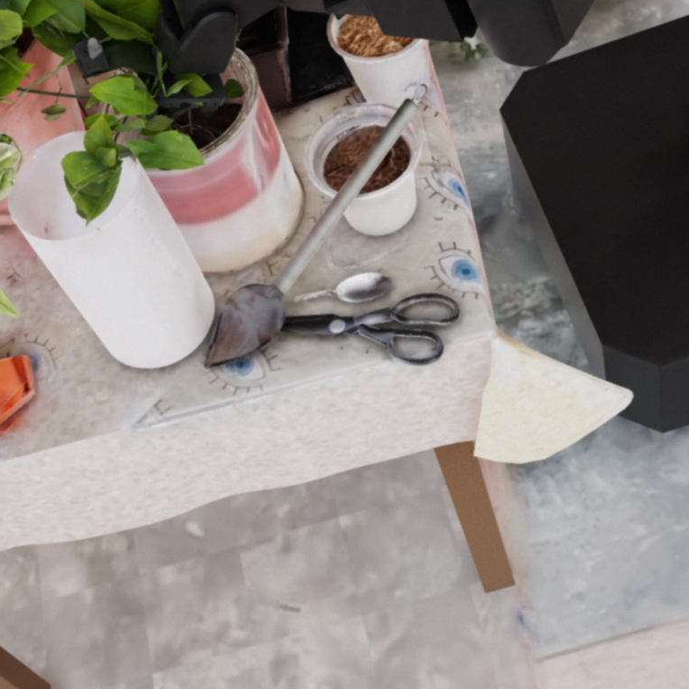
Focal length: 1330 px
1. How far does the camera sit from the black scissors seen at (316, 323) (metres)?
1.36 m
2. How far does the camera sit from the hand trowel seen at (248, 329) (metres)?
1.37 m
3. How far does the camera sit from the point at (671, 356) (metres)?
1.89 m
